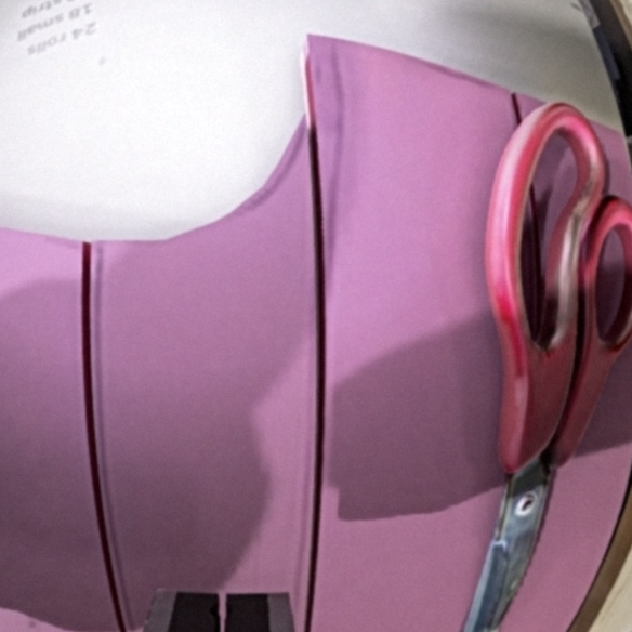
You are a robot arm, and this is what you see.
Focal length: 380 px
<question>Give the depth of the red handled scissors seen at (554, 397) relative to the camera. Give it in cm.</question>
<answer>10.4 cm</answer>
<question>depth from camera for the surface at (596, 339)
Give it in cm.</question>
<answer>10.5 cm</answer>
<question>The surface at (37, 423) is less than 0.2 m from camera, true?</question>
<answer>Yes</answer>
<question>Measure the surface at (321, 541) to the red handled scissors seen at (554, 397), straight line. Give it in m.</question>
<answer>0.086 m</answer>
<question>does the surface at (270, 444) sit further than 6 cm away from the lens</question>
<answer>Yes</answer>
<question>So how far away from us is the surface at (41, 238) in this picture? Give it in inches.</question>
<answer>3.5 in</answer>
